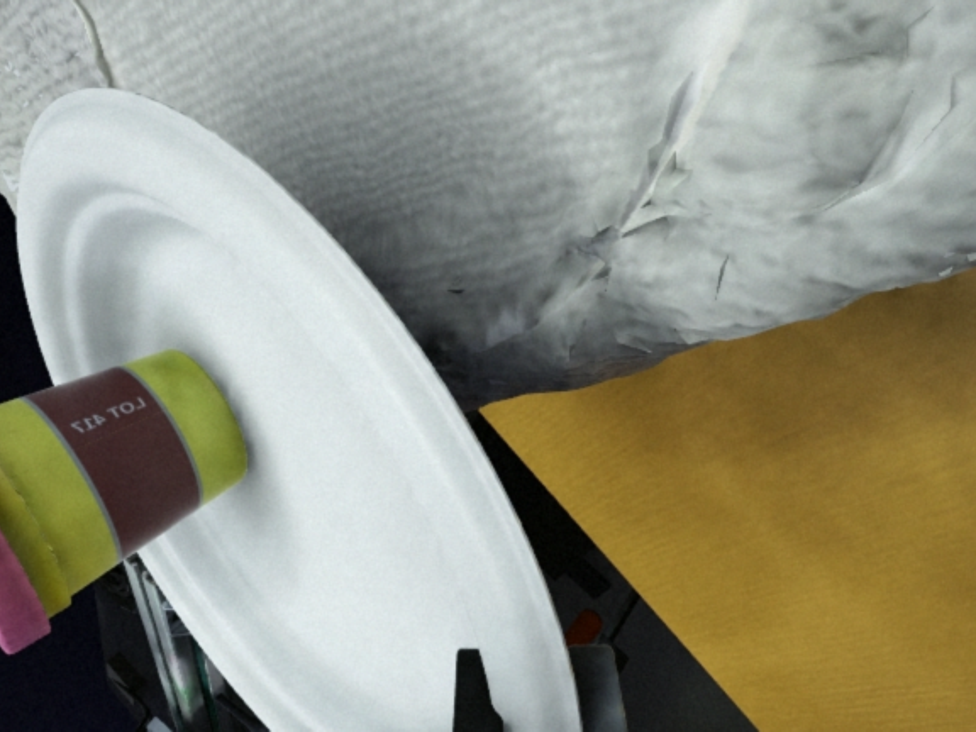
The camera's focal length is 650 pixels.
Relative to my fingers, the play dough tub at (109, 478) is on my left.
Depth-wise, along the approach, the play dough tub at (109, 478) lies in front of the fingers by 1.4 in.
